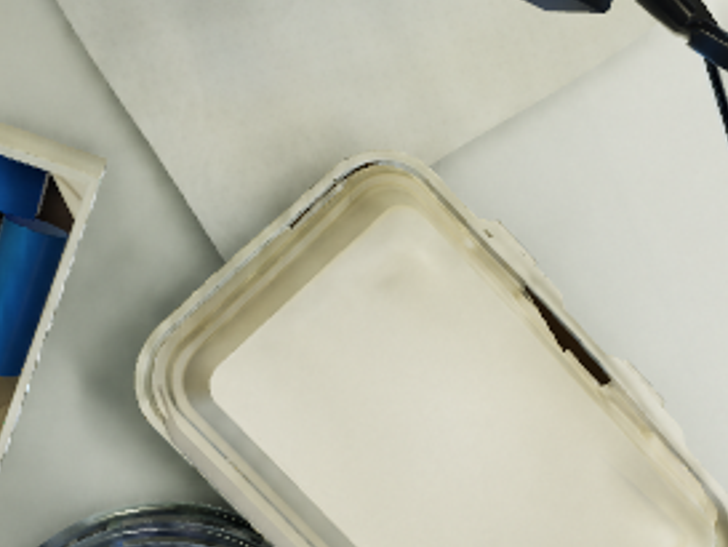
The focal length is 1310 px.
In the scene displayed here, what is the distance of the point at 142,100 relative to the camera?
0.538 meters

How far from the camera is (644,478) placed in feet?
1.751

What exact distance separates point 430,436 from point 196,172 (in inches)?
5.66

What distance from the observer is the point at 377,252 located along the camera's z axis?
502 millimetres

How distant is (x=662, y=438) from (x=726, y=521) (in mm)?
46

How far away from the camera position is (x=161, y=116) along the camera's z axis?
0.541 metres

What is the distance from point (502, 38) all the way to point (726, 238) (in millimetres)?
137

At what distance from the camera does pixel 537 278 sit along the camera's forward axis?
1.784 feet

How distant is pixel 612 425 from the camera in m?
0.528

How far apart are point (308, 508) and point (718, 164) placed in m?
0.236

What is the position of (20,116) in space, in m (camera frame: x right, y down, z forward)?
(-0.145, -0.066, 0.541)

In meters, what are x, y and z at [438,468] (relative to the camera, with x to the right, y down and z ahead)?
(0.028, 0.074, 0.521)

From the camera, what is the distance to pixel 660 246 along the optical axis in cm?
59.3

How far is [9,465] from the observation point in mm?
569

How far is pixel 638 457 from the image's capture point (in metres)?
0.532

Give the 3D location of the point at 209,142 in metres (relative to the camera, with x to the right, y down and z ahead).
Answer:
(-0.065, -0.055, 0.547)
